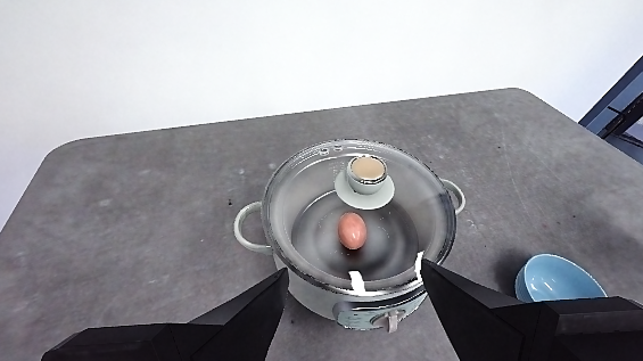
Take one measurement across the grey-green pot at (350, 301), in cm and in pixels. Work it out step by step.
True span ≈ 15.6 cm
Edge pixels: (292, 295), (416, 308)
Apparent span = sqrt((416 - 292)^2 + (308 - 295)^2) = 125 px
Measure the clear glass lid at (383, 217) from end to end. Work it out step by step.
True span ≈ 22.6 cm
Edge pixels: (261, 217), (456, 217)
Apparent span = 456 - 261 = 195 px
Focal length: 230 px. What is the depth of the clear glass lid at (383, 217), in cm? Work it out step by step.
Distance from the camera = focal length * true span / apparent span = 230 * 22.6 / 195 = 26.7 cm
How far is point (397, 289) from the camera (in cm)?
21.8
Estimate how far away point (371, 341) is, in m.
0.315
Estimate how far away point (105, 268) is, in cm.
34.2
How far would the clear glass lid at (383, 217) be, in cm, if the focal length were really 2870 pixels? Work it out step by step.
Distance from the camera = focal length * true span / apparent span = 2870 * 22.6 / 195 = 332.6 cm
